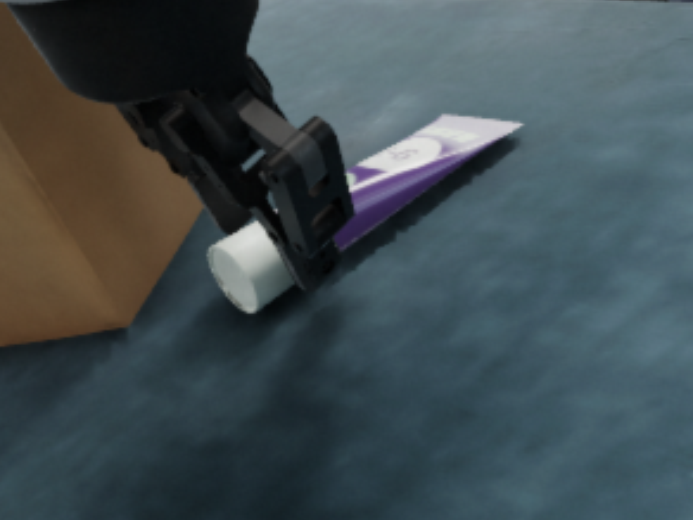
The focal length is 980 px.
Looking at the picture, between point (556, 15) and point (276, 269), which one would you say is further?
point (556, 15)

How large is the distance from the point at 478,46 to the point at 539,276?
0.246 meters

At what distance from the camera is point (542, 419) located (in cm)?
32.6

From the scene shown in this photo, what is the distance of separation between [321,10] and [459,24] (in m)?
0.144

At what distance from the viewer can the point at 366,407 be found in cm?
36.0

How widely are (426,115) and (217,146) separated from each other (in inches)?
8.37

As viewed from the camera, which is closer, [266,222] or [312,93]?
[266,222]

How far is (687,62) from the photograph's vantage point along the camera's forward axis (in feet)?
1.622

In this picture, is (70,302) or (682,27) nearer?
(70,302)

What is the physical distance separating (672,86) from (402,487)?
0.268 m

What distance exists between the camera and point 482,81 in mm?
551

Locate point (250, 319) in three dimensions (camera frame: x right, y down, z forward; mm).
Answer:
(-41, 26, 430)

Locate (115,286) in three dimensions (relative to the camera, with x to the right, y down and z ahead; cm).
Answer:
(-10.3, 1.2, 44.9)

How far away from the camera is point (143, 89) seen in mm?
313

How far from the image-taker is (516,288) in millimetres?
388

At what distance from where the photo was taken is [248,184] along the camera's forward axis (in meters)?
0.362

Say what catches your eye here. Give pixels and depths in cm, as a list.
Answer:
- toothpaste tube [373, 205]: 44.1 cm

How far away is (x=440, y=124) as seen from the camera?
0.501 m
